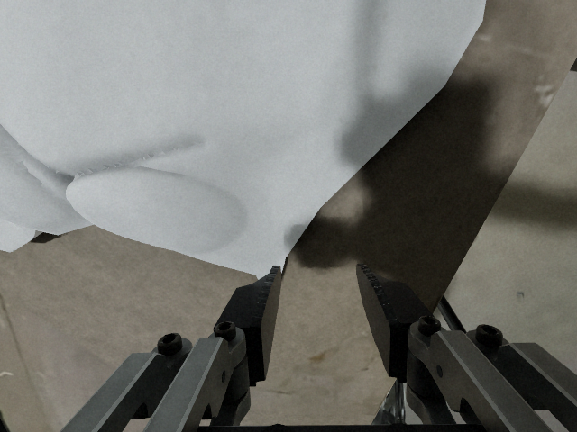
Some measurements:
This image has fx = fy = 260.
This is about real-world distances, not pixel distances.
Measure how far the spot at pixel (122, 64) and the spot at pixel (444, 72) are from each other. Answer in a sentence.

The Euclidean distance from the spot at pixel (122, 64) to the spot at pixel (444, 72) measures 133 mm.

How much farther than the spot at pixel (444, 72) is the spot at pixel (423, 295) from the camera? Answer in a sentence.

The depth gap between the spot at pixel (444, 72) and the farther spot at pixel (423, 295) is 75 mm.

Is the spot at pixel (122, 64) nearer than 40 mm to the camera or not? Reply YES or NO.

NO

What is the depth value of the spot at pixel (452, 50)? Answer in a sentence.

The estimated depth of the spot at pixel (452, 50) from the camera is 116 mm.

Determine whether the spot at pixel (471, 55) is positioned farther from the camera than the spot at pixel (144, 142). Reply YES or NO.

YES

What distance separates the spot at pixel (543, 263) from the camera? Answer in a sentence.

In this image, the depth of the spot at pixel (543, 263) is roughly 824 mm.

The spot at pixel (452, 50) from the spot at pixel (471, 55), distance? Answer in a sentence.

The actual distance between the spot at pixel (452, 50) and the spot at pixel (471, 55) is close to 23 mm.

